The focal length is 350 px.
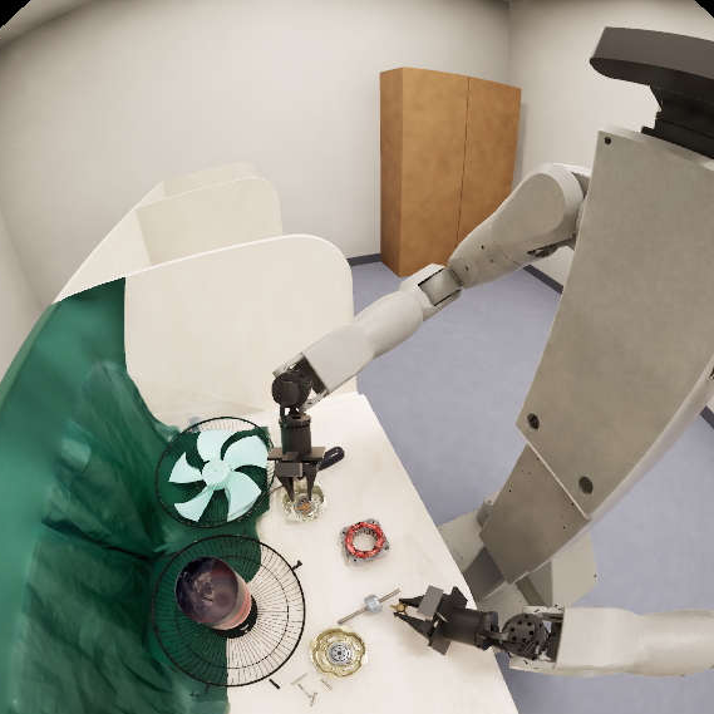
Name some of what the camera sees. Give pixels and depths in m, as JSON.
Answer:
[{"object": "black fan guard", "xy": [220, 633], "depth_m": 0.461}, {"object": "mint green fan blade", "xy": [240, 456], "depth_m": 0.755}, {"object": "black red motor cover", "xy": [222, 600], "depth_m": 0.474}]

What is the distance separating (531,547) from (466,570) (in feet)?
1.516

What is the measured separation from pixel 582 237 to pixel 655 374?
15.5 centimetres

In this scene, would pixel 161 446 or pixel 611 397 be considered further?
pixel 161 446

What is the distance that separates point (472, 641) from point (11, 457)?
66.8 cm

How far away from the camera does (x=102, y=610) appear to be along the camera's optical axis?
1.063ft

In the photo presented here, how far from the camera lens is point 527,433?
0.462 m

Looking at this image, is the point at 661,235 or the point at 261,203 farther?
the point at 261,203

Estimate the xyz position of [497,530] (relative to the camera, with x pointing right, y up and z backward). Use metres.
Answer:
(0.322, -0.389, -0.692)

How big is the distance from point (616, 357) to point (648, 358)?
0.129 ft

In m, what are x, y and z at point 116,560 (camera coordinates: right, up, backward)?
(-0.390, -0.312, -0.404)

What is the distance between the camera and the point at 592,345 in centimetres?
32.3

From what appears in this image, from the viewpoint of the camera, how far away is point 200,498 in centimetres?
66.4

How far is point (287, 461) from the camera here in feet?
1.790

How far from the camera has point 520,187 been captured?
45.7 cm

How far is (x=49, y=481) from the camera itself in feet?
1.066

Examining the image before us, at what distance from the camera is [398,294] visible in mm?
741

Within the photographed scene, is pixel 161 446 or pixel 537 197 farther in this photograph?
pixel 161 446
